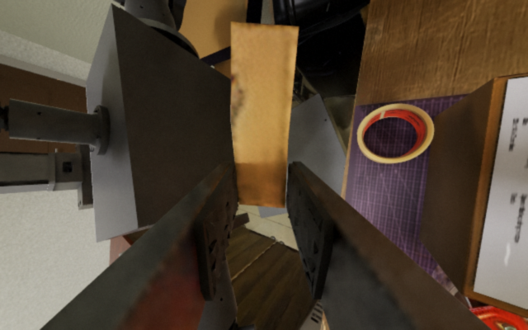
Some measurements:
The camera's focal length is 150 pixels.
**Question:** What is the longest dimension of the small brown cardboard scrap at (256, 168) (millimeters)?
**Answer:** close to 74 mm

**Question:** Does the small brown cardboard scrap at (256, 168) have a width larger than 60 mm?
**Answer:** No

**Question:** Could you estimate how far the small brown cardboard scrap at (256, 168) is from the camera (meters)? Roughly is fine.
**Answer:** About 0.07 m from the camera.

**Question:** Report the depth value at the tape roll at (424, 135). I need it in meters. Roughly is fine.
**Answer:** Depth: 0.23 m.

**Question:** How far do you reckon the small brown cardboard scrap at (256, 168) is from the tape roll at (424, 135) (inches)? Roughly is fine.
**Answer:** My estimate is 11 in.

